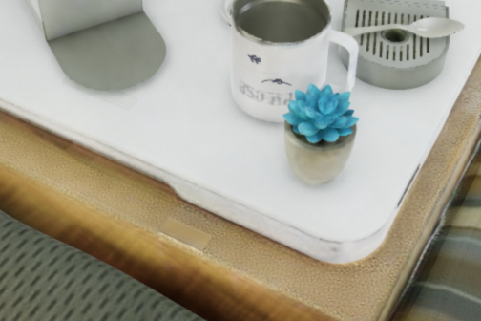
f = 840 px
Confirm or deny: the blue plant at x=320, y=161 is wider than 2.8 centimeters. Yes or no?
Answer:
Yes
Give me the depth of the white container at x=280, y=39.
Answer:
Approximately 81.6 centimeters
